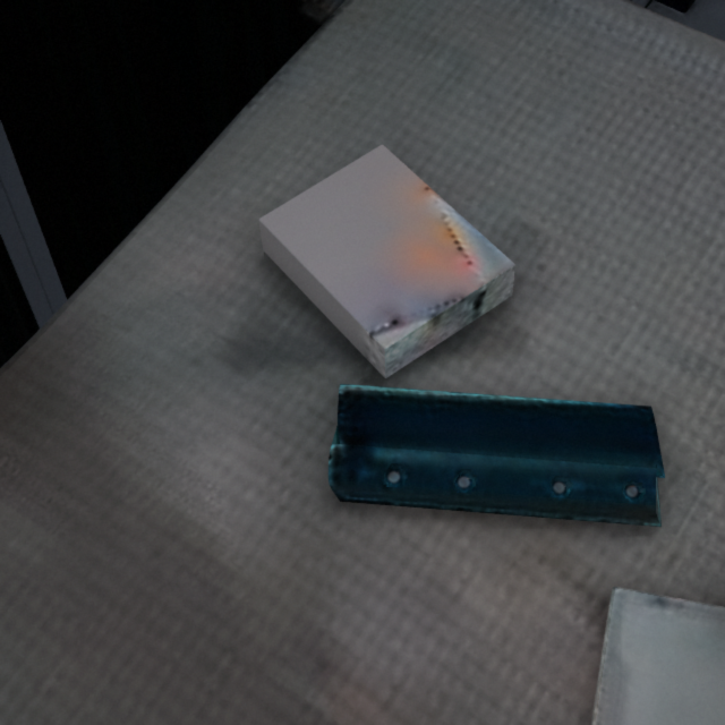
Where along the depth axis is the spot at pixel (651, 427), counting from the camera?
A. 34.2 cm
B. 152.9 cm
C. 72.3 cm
C
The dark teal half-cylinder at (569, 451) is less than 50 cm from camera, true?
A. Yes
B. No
B
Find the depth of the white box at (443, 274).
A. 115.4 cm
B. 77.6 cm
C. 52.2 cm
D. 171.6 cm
B
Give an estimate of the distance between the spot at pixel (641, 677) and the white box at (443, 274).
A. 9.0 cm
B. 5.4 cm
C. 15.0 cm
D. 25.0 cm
D
